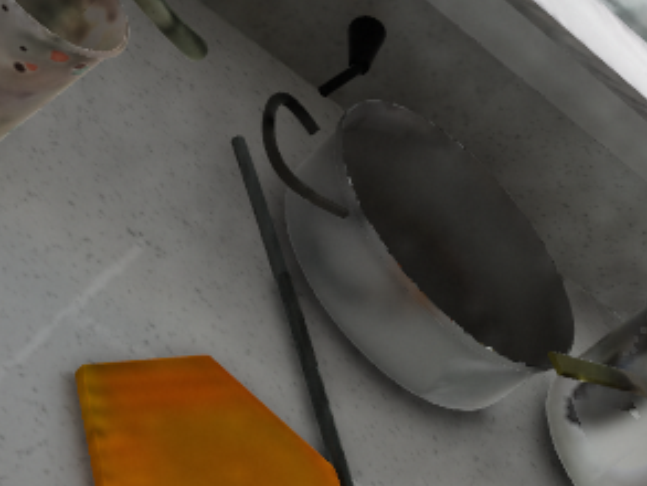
- Give an estimate of the distance between the pan at pixel (473, 270) and the spot at pixel (215, 34).
- approx. 0.251 m
- What's the distance between the spot at pixel (345, 239) and the spot at pixel (151, 365)?
- approx. 0.199 m
- How much farther into the scene does the pan at pixel (473, 270) lie than the spot at pixel (151, 365)?
- approx. 0.339 m
- In this picture, how far from the camera is the spot at pixel (550, 328)?
- approx. 1.121 m
- need distance the spot at pixel (462, 385) to the spot at pixel (550, 328)
- approx. 0.121 m
- distance from camera to the spot at pixel (345, 239)?
- approx. 1.006 m
